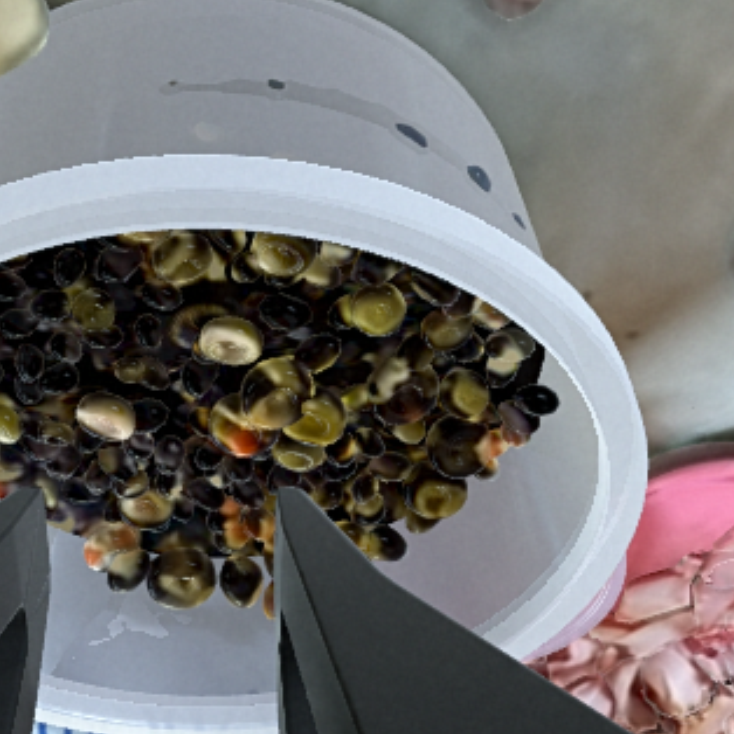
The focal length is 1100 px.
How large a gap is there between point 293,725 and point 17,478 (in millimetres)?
213

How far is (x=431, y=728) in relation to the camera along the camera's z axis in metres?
0.067

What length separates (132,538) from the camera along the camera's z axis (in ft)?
1.046

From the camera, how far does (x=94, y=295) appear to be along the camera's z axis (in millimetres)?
254

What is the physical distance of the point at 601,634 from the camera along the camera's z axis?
1.513ft

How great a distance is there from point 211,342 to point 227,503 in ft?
0.248

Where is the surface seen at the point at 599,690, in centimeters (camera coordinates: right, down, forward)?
(9.7, 13.6, 48.2)

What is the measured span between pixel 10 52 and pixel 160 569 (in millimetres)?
156

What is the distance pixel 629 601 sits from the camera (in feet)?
1.466

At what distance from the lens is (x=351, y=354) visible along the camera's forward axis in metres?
0.286

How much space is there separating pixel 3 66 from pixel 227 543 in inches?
5.83

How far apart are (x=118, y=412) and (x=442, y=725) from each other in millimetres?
209

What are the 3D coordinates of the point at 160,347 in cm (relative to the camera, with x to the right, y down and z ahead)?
(-5.3, -0.5, 27.8)

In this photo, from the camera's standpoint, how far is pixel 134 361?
26.6 cm

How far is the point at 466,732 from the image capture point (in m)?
0.066

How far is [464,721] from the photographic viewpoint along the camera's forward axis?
0.222ft

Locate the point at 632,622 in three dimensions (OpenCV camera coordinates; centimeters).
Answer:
(10.5, 10.2, 45.9)
